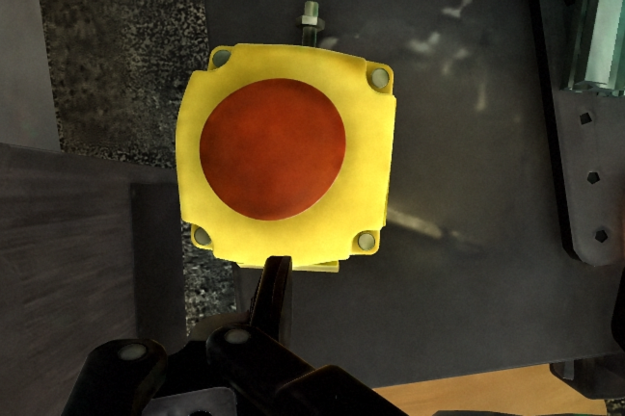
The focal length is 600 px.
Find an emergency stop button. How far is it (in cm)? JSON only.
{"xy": [312, 201], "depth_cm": 17.0}
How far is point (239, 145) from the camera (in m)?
0.166
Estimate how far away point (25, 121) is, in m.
0.895
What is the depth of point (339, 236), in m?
0.199
